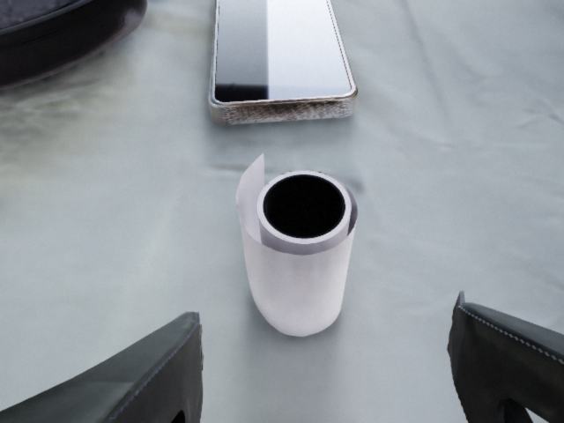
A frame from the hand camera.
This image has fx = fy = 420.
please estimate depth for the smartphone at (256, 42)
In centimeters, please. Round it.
26 centimeters
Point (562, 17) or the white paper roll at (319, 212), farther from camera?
point (562, 17)
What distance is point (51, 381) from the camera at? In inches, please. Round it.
6 inches
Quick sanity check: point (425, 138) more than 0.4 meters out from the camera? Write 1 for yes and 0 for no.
0
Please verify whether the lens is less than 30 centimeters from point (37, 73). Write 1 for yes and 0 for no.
1
